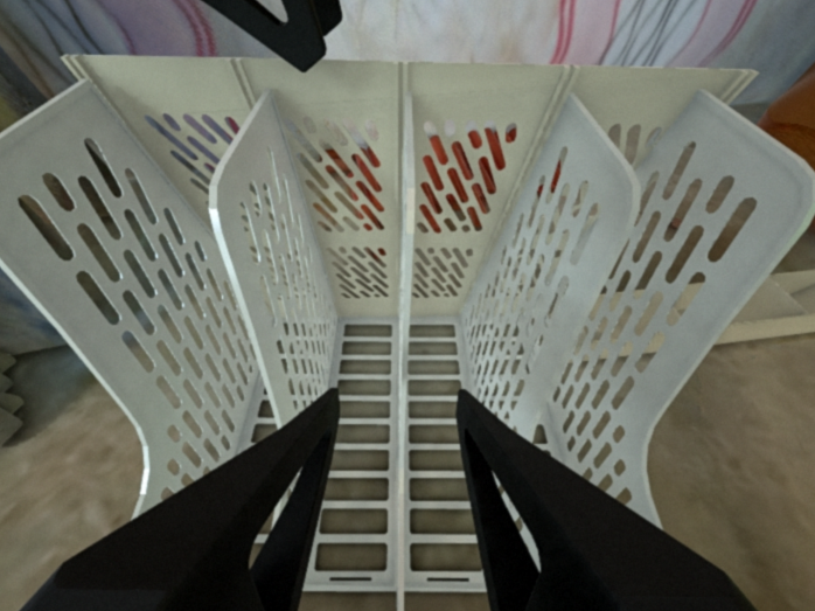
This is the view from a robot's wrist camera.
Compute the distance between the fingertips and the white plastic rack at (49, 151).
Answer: roughly 19.4 centimetres
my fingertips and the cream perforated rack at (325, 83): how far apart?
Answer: 16.1 centimetres in a straight line.
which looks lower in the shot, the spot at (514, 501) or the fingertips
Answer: In the shot, the spot at (514, 501) appears lower than the fingertips.
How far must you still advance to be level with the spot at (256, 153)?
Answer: About 5.6 centimetres.
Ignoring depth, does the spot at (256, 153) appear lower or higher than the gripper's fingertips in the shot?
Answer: The spot at (256, 153) is higher in the shot.
